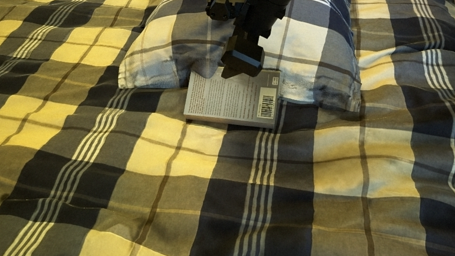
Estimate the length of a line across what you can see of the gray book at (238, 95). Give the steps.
Actual span: about 17.1 cm
Edges: (187, 90), (277, 100)
Apparent span = sqrt((277 - 187)^2 + (100 - 90)^2) = 91 px
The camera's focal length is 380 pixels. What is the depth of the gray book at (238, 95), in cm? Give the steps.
Depth = focal length * actual span / apparent span = 380 * 17.1 / 91 = 71.4 cm
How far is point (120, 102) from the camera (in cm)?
75.8
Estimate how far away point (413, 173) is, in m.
0.59
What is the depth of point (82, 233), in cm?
51.8
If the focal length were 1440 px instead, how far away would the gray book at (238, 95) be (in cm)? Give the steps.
Depth = focal length * actual span / apparent span = 1440 * 17.1 / 91 = 270.6 cm
